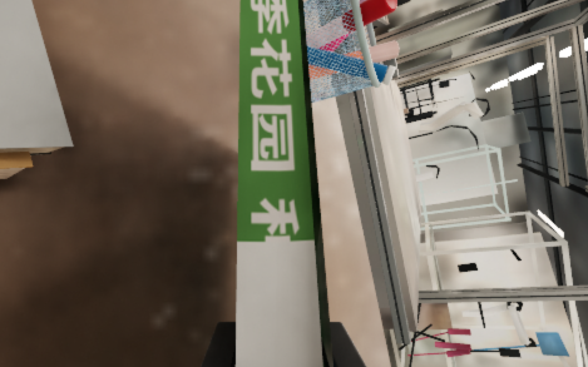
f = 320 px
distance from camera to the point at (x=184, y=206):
7.2 inches
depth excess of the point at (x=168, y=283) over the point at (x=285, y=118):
3.6 inches
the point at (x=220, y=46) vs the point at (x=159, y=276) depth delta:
3.9 inches
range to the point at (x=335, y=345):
2.3 inches
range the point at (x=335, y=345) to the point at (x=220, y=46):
9.8 inches
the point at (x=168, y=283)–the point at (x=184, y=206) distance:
1.8 inches
